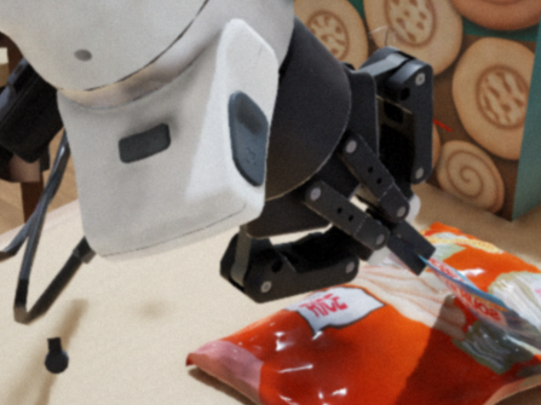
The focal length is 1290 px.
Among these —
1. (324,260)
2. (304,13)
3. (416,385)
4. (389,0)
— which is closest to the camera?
(324,260)

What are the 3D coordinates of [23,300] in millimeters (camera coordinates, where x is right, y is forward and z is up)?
(-108, 570, -43)

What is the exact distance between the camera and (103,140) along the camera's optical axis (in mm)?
453

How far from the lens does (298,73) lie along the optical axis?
1.587ft

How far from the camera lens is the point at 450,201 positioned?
0.875 m

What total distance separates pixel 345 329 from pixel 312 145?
0.232 meters

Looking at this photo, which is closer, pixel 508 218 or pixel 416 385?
pixel 416 385

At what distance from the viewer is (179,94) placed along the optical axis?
17.32 inches

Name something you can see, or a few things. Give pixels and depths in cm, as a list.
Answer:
- blue packet [494, 311]: 62.9 cm

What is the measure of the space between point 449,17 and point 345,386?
270 millimetres

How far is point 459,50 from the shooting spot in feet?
2.719

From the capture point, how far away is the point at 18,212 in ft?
7.837

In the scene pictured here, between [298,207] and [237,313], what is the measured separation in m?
0.226

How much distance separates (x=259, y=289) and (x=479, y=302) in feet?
0.447

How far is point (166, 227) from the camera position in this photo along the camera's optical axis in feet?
1.429

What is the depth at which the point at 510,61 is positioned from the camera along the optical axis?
0.804 m

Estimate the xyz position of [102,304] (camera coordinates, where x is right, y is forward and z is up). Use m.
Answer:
(-0.099, 0.770, -0.060)

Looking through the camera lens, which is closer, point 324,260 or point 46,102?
point 46,102
